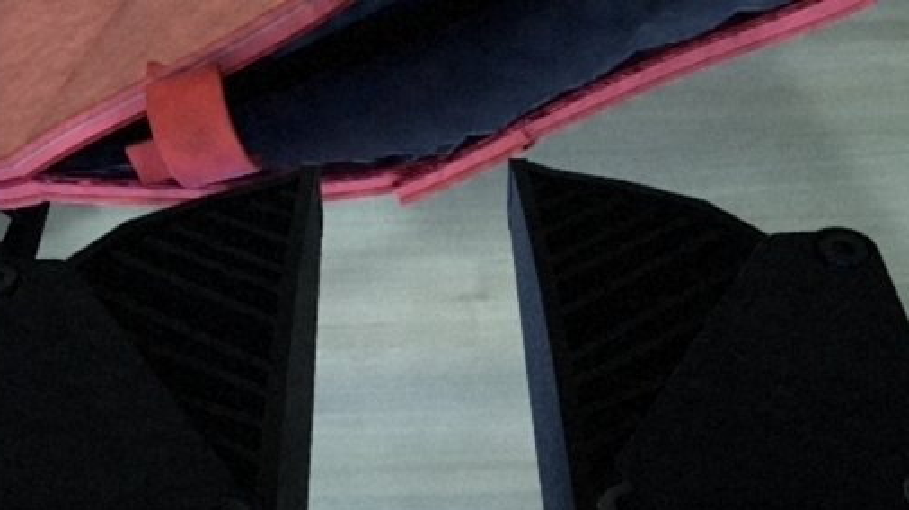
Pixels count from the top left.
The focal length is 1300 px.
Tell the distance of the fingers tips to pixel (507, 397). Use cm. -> 20.1 centimetres
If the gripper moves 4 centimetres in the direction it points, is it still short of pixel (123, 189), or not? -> no
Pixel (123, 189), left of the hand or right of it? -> left
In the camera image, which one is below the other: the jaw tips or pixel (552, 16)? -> the jaw tips
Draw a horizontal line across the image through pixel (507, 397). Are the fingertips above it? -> yes
